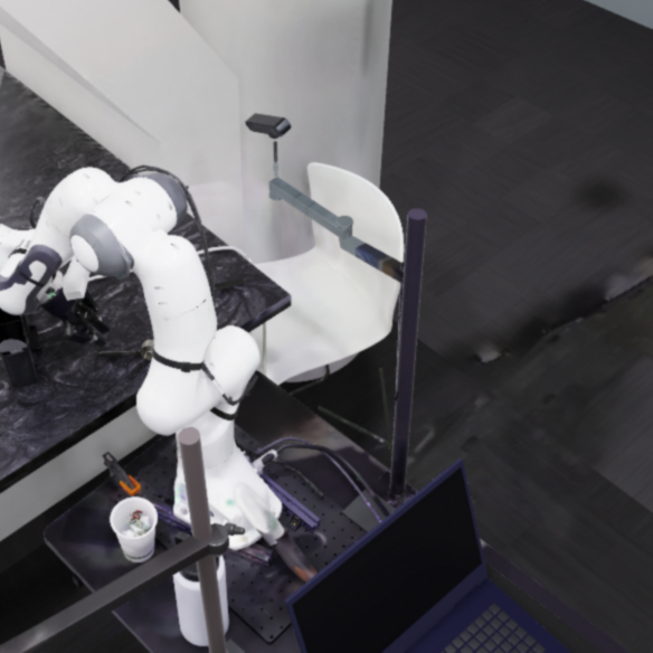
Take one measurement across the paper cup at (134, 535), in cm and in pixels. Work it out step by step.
Real size ≈ 12.8 cm
Edges: (134, 497), (134, 562)
Size in the image = 562 - 497 = 65 px
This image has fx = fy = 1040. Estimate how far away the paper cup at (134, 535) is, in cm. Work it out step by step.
Depth = focal length * real size / size in the image = 1040 * 12.8 / 65 = 204.8 cm
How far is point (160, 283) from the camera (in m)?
1.681
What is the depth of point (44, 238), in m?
1.846
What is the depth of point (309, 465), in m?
2.174
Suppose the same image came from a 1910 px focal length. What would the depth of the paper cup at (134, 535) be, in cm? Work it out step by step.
Depth = focal length * real size / size in the image = 1910 * 12.8 / 65 = 376.1 cm
